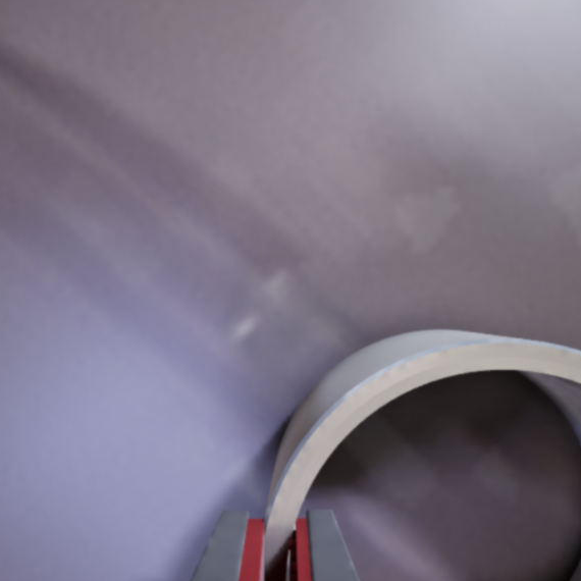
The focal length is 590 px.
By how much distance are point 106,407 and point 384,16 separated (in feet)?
0.410

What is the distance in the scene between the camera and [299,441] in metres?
0.106

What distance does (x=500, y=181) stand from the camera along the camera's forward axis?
155 mm

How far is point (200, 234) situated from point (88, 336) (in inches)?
1.55

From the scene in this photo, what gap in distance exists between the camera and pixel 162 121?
0.155 meters

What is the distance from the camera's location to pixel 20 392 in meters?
0.153

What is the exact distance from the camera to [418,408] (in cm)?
15.3

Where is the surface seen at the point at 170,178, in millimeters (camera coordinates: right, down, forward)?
(-31, -29, 154)

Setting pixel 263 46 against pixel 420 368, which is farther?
pixel 263 46

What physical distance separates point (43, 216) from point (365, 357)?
9.1 centimetres

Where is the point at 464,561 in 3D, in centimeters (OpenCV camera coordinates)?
(4.5, 7.0, 15.2)

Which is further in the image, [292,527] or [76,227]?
[76,227]

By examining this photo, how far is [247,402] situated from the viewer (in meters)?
0.153

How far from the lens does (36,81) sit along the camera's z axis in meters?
0.155

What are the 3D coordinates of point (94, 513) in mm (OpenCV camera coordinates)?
(-51, 58, 152)

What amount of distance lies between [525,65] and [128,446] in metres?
0.143

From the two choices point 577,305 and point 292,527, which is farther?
point 577,305

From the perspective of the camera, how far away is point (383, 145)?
15.5 centimetres

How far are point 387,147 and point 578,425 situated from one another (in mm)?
84

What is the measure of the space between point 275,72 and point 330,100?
16mm

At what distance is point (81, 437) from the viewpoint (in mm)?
152
